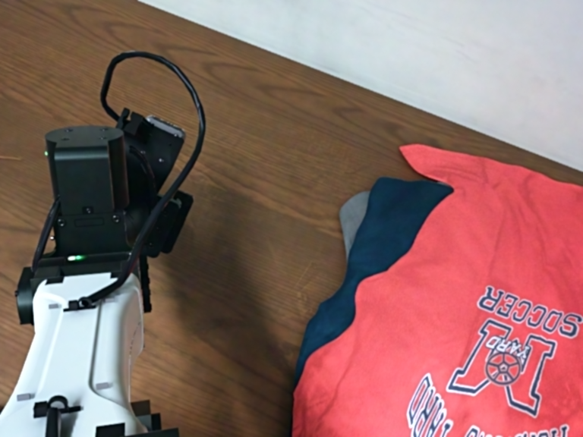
The distance from the camera to pixel column 494, row 198 is 86.3cm.
Relative to the camera, the dark blue cloth near column 391, row 196 sits at a depth of 83.2cm.
As the crow flies, pixel column 494, row 198 to the dark blue cloth near column 391, row 196 is 16.8cm.
